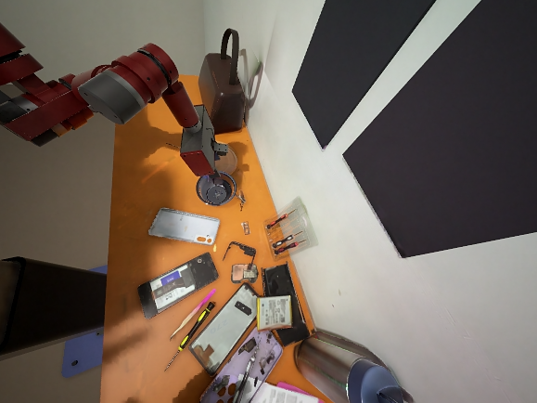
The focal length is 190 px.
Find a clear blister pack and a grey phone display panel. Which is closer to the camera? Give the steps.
Clear blister pack: pixel (288, 237), depth ≈ 50.1 cm
Grey phone display panel: pixel (223, 334), depth ≈ 42.9 cm
Comparison: 42.9 < 50.1
Closer: grey phone display panel
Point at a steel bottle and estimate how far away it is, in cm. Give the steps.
Pixel: (331, 359)
Opposite edges: (316, 388), (340, 348)
Apparent span = √((340 − 316)² + (388 − 348)²) = 47 px
Actual span ≈ 9.3 cm
Distance = focal length × actual span ÷ apparent span = 190 × 9.3 ÷ 47 = 37.6 cm
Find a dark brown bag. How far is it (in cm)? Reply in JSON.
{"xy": [217, 94], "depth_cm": 63.0}
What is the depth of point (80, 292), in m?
0.514
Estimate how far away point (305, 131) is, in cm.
40.8
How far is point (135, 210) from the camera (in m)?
0.514
